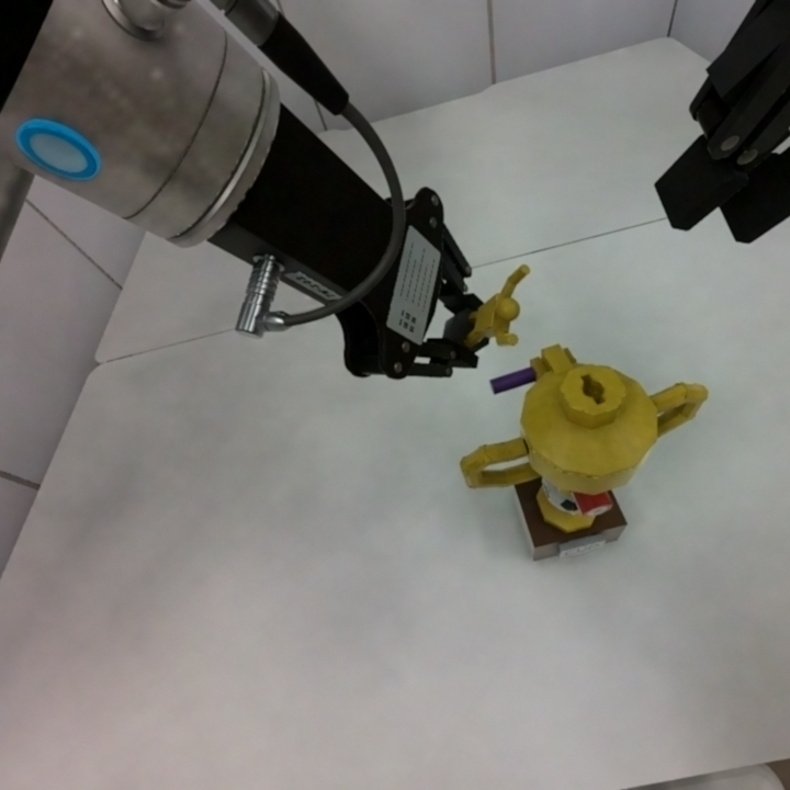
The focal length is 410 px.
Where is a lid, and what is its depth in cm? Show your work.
Location: (554, 420)
Edge pixels: (526, 391), (650, 448)
Size in pixels = √((650 − 526)² + (448 − 391)²) = 136 px
Actual size ≈ 7.3 cm
Depth = focal length × actual size / size in pixels = 410 × 7.3 / 136 = 22.0 cm
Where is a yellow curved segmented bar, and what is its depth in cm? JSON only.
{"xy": [494, 451], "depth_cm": 23.6}
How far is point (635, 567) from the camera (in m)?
0.357
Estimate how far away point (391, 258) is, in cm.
12.7
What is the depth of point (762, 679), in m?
0.302
